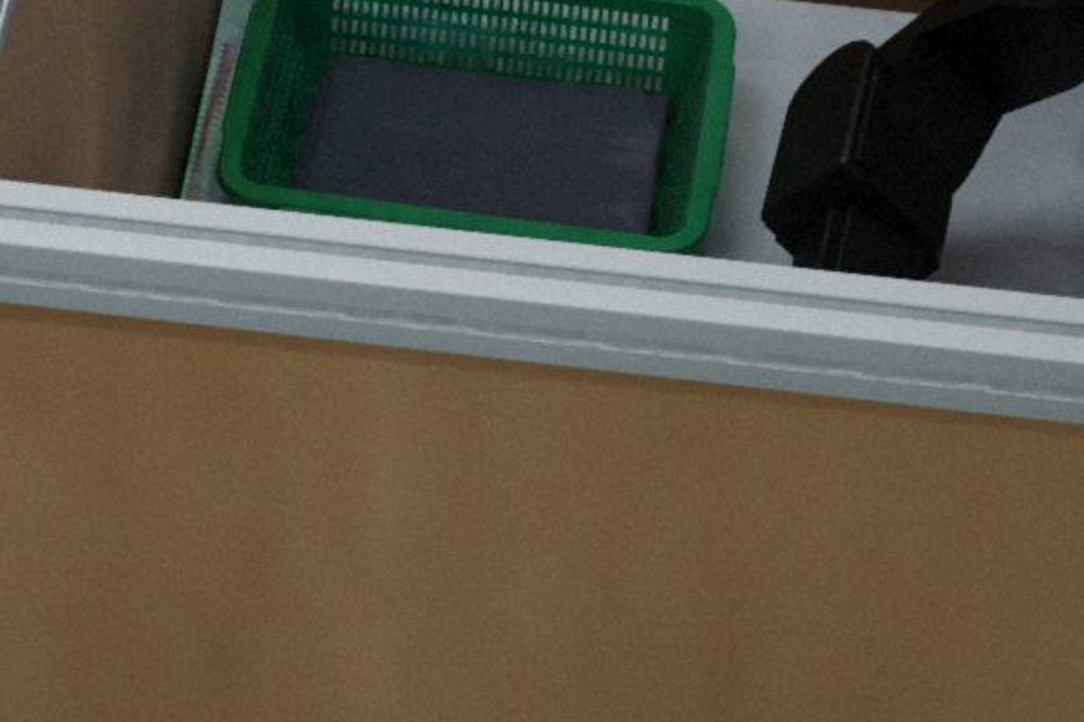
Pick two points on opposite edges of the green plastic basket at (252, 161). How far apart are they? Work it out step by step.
Real size ≈ 35.6 cm
Edges: (235, 72), (728, 126)
Size in the image = √((728 - 235)² + (126 - 72)²) = 496 px
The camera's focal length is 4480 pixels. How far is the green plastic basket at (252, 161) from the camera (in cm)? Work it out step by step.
Distance = focal length · real size / size in the image = 4480 · 35.6 / 496 = 321.5 cm
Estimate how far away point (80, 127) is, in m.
2.727
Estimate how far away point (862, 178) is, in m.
2.943
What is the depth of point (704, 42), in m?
3.283
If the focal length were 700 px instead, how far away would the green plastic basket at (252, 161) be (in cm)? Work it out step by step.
Distance = focal length · real size / size in the image = 700 · 35.6 / 496 = 50.2 cm
